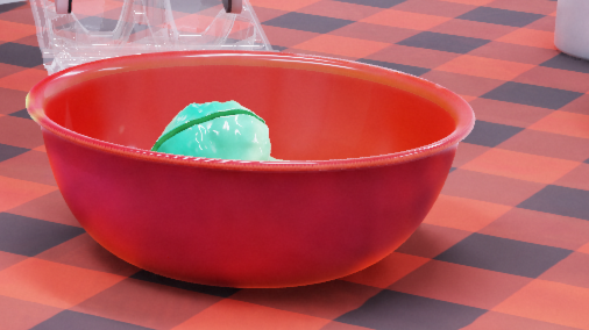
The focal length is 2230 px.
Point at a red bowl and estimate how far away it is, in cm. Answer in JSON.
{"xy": [240, 234], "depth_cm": 74.7}
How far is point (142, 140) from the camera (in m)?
0.866
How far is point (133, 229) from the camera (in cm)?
76.2
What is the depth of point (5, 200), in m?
0.872
